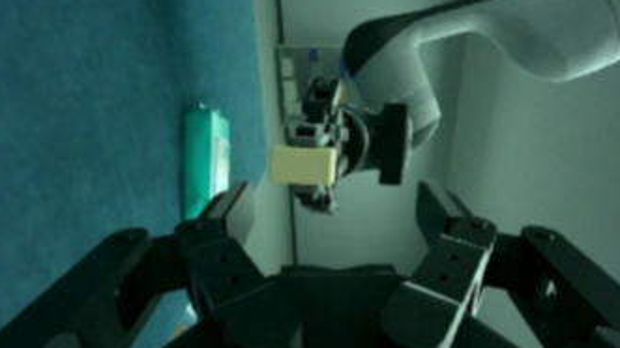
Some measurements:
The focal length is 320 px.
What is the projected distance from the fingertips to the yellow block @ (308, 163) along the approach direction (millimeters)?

58

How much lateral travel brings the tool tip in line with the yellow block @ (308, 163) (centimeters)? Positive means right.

-1.7

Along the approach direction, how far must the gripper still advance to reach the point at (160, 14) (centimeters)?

32.8

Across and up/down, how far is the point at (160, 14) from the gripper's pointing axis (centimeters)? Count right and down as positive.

(-22.5, -11.0)

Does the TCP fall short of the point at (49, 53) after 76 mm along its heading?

Yes.

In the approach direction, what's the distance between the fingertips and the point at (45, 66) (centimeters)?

13.2

